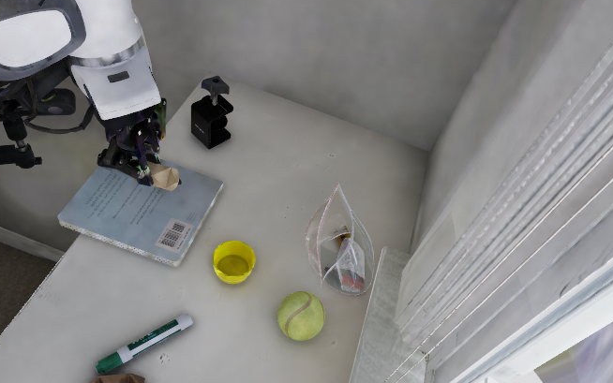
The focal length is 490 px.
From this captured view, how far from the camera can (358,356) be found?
591 millimetres

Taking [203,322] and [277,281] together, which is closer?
[203,322]

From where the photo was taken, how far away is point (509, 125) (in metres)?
0.436

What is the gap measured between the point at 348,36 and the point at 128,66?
41.4 cm

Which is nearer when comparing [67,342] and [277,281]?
[67,342]

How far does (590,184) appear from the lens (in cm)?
34.9

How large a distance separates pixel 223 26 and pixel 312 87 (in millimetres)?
191

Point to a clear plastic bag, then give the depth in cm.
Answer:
[349,279], 70.7 cm

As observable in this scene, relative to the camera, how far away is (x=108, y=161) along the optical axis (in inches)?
23.33

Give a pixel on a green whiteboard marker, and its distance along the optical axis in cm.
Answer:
(153, 339), 61.5 cm

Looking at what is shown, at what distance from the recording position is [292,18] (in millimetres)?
827

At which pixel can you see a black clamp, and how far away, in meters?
[204,125], 0.802 meters

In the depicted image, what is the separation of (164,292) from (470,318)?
39.8 cm

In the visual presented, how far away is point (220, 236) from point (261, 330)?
157 millimetres

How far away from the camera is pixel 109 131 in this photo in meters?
0.590

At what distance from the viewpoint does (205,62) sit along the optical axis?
952mm

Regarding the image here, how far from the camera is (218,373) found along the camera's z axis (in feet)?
2.034

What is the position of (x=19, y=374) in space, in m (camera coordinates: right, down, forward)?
(-0.331, 0.211, 0.581)

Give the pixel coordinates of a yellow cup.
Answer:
[230,270]

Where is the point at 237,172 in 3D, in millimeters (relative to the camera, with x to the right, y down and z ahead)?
(-114, -31, 822)

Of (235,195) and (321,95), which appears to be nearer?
(235,195)

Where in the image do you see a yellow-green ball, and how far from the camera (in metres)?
(303, 308), 0.626 metres
